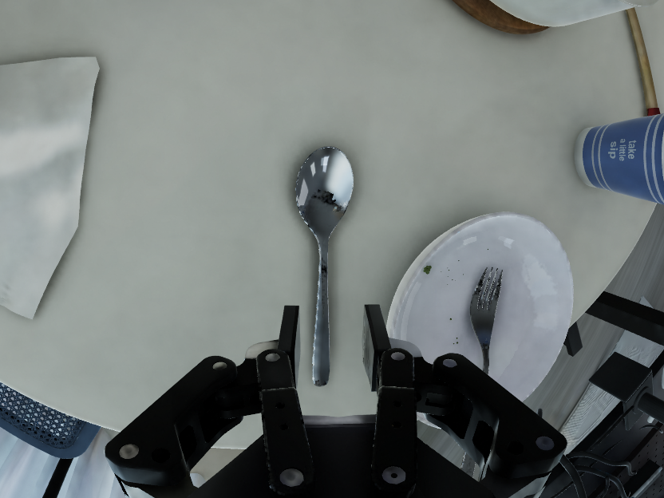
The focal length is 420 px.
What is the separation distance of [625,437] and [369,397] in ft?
1.68

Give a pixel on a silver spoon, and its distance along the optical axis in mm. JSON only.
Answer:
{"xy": [315, 203], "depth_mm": 292}

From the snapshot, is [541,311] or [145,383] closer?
[145,383]

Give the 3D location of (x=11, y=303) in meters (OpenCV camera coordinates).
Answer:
(-0.236, 0.044, 0.242)

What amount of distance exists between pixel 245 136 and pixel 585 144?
1.021ft

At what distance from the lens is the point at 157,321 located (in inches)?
10.96

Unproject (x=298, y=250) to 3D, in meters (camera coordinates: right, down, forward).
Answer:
(-0.024, 0.001, 0.297)

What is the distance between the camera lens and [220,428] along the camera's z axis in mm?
139

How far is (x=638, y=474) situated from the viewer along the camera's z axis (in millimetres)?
527

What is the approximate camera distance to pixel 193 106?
0.26 metres

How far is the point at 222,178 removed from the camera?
0.896ft

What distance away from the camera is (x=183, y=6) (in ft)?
0.79

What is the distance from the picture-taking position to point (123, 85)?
0.793 ft

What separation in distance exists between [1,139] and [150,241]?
12.8 cm

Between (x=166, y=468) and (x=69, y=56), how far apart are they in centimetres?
27.0

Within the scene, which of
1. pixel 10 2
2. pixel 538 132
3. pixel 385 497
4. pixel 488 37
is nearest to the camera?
pixel 385 497

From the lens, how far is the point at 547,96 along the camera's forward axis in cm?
33.4

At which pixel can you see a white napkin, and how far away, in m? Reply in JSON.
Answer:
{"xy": [3, 187], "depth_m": 0.213}

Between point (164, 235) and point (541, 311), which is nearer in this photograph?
point (164, 235)
